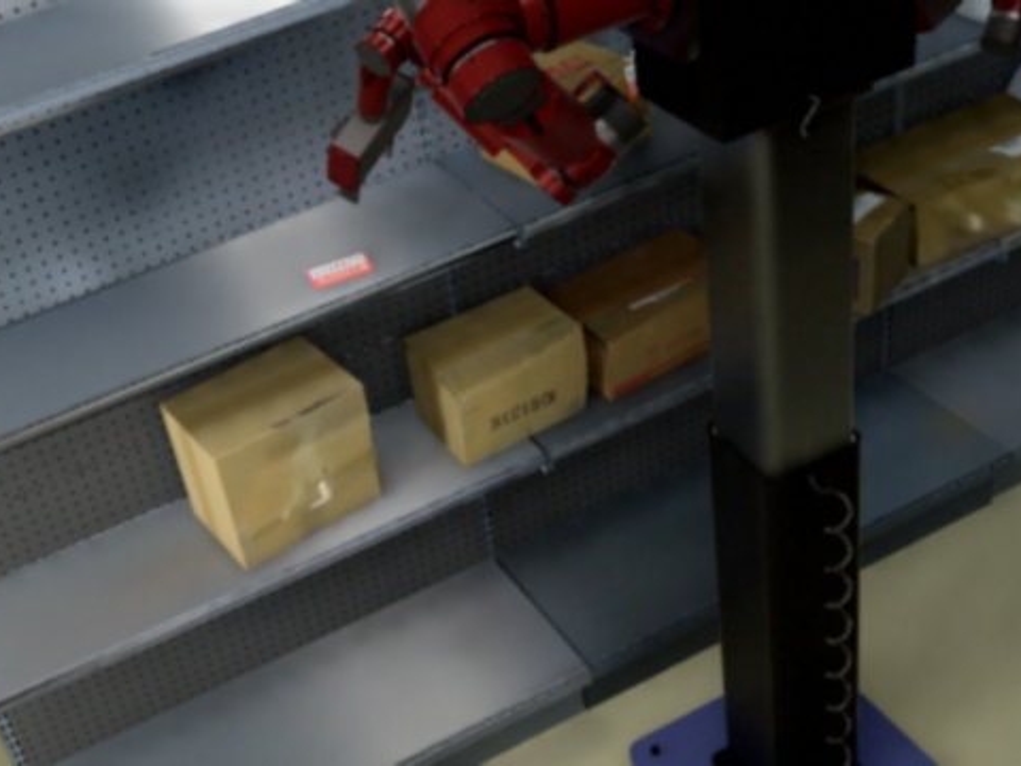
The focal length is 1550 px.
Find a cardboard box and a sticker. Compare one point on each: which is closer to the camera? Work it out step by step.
Cardboard box: at (503, 352), depth ≈ 252.7 cm
Sticker: at (360, 267), depth ≈ 227.3 cm
Comparison: 227.3 < 252.7
Answer: sticker
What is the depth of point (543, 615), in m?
2.92
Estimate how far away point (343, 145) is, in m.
2.02
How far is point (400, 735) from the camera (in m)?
2.73
